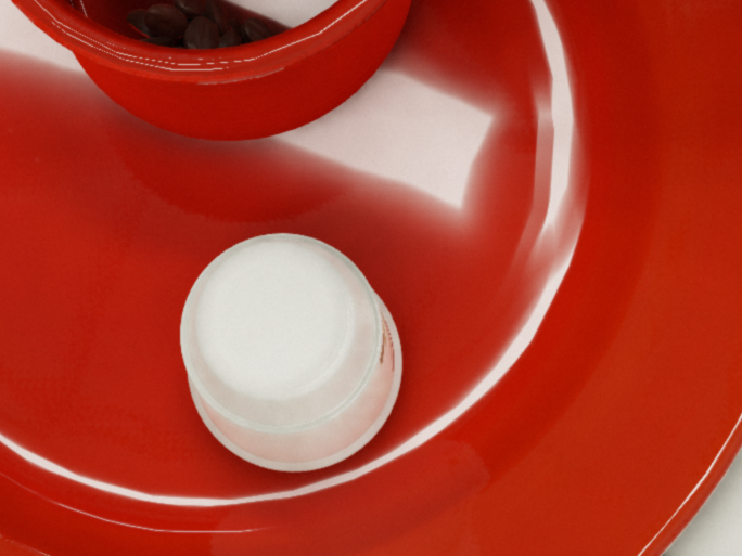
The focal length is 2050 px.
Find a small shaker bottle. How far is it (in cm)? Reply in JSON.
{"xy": [320, 447], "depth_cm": 41.1}
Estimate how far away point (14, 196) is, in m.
0.444
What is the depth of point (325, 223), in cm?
44.1
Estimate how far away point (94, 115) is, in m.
0.447
